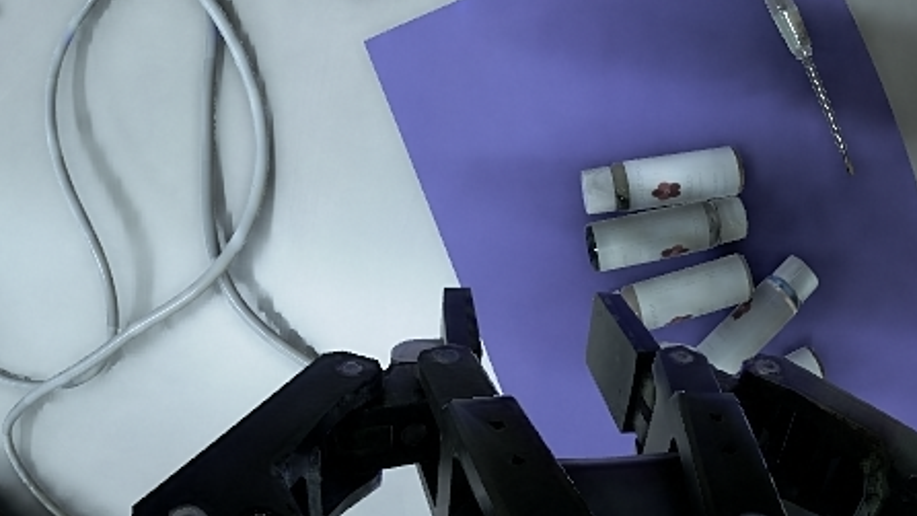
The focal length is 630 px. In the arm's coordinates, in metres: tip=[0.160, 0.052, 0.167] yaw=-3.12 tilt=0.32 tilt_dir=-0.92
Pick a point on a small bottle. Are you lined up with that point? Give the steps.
Small bottle: at (687, 233)
Where the gripper would land: (533, 271)
Gap right in the image ≈ 0.072 m
Gap up in the image ≈ 0.021 m
Image right, in the arm's axes = (cos(yaw), sin(yaw)) = (cos(-3.12), sin(-3.12)) = (-1.000, -0.022)
Image up, in the arm's axes = (-sin(yaw), cos(yaw)) = (0.022, -1.000)
Move = gap right × image right + gap up × image up = 0.072 × (-1.000, -0.022) + 0.021 × (0.022, -1.000) = (-0.072, -0.023) m
Target = tip + move = (0.160, 0.052) + (-0.072, -0.023) = (0.088, 0.029) m
Distance to move = √((-0.072)² + (-0.023)²) = 0.076 m
Lined up (within 0.02 m)? 0.076 ≥ 0.02, so no
